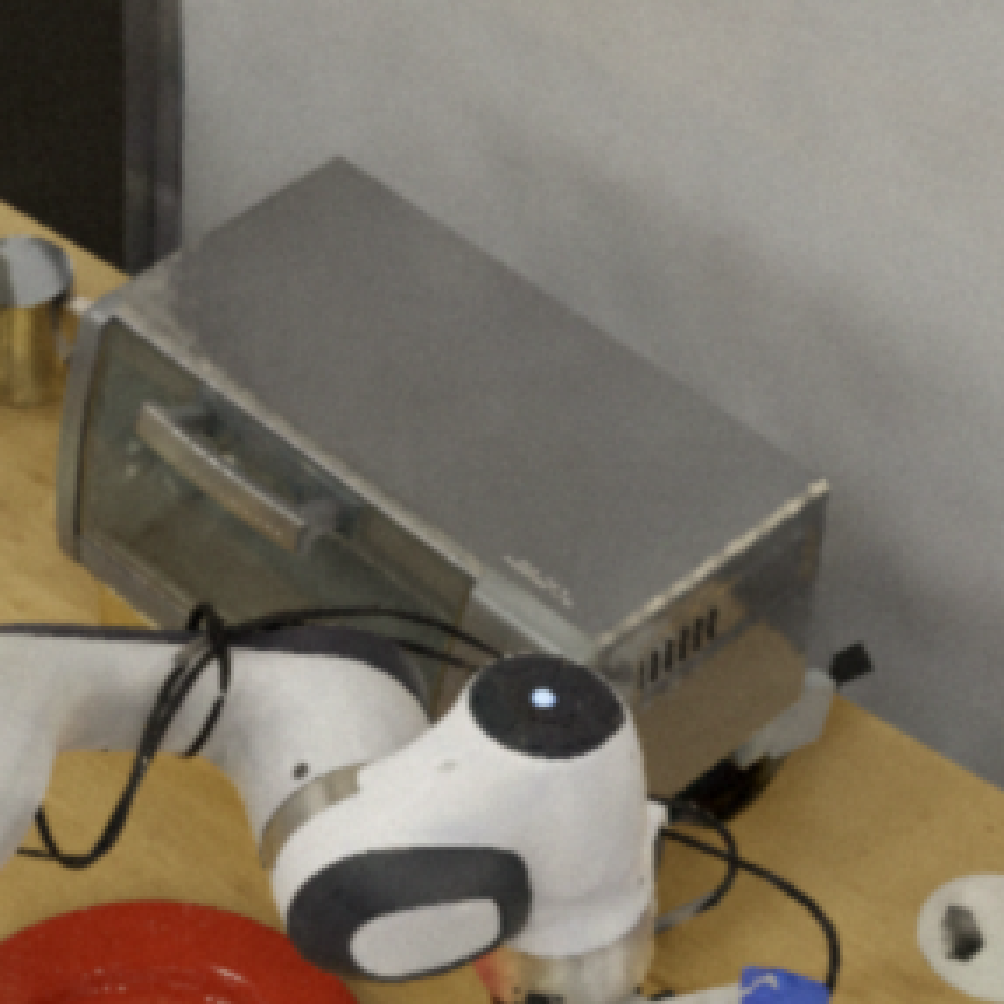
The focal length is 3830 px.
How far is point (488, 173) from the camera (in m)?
2.549
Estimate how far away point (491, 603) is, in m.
1.984
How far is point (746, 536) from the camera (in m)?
2.015
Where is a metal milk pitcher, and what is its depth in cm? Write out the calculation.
Pixel: (5, 299)
Endpoints: (27, 234), (27, 408)
Size in pixels = 408 - 234 = 174 px
Real size ≈ 11.1 cm
Depth = focal length · real size / size in pixels = 3830 · 11.1 / 174 = 244.3 cm
